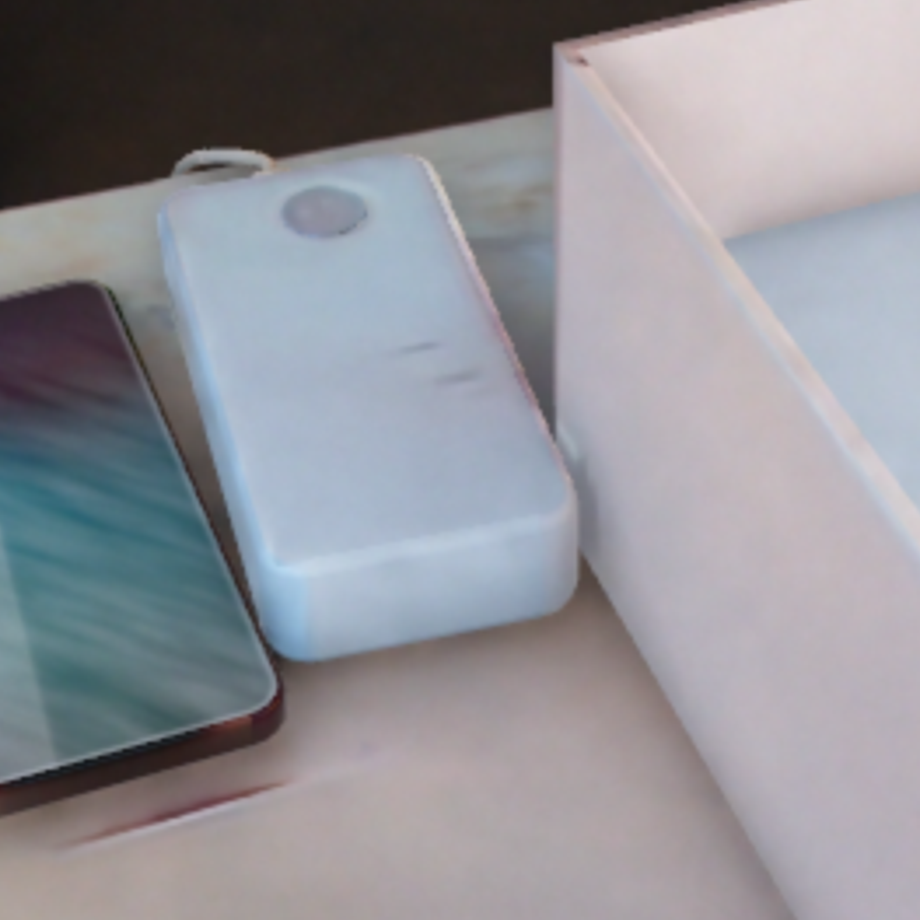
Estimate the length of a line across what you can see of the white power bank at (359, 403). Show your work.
True size ~ 7.3 cm
Opposite edges: (209, 446), (517, 359)
Size in the image = sqrt((517 - 209)**2 + (446 - 359)**2) = 320 px
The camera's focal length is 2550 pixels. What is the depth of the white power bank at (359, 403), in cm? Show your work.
Depth = focal length * true size / size in the image = 2550 * 7.3 / 320 = 58.2 cm
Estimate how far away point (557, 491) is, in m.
0.548
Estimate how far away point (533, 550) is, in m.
0.546
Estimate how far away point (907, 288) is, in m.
0.534
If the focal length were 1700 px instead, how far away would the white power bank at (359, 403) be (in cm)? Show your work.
Depth = focal length * true size / size in the image = 1700 * 7.3 / 320 = 38.8 cm
